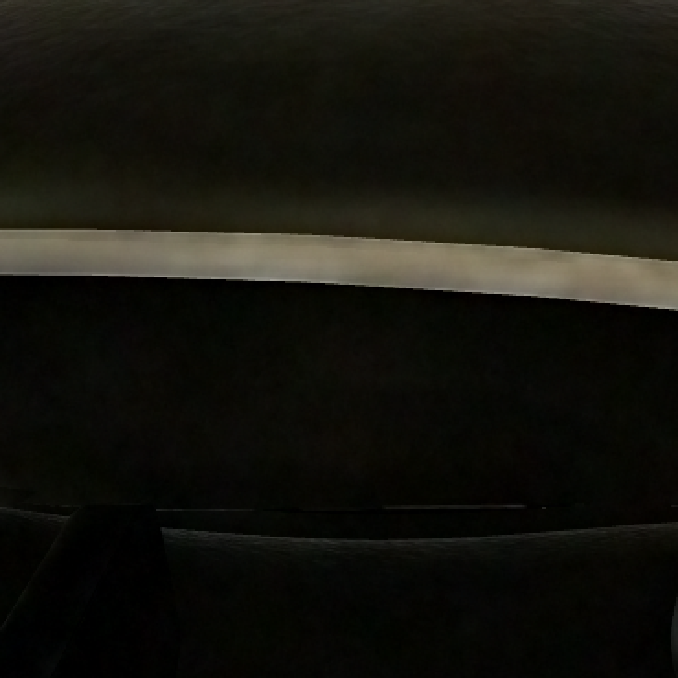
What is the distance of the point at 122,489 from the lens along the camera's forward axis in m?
0.101

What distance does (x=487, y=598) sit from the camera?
4.42 inches

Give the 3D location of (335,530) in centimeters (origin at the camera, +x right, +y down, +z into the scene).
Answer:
(0.0, 2.3, 9.6)

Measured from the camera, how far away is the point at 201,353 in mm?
97

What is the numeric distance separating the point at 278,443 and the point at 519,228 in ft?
0.242

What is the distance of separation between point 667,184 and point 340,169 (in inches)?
0.50

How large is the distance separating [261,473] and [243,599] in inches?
1.11

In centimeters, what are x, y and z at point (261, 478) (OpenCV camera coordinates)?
(-0.9, 1.7, 9.8)

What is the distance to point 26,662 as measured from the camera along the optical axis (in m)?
0.061

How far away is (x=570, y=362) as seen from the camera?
91mm

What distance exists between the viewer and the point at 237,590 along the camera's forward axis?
116 mm

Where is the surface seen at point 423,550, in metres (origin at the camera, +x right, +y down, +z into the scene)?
(0.011, 0.027, 0.103)

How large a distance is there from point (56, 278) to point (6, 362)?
14mm

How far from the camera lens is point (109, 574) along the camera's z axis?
69 mm

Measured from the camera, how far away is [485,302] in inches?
3.54

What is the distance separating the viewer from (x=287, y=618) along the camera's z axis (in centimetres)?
11.7

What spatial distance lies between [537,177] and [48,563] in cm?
5.8

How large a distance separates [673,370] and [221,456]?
5.6cm
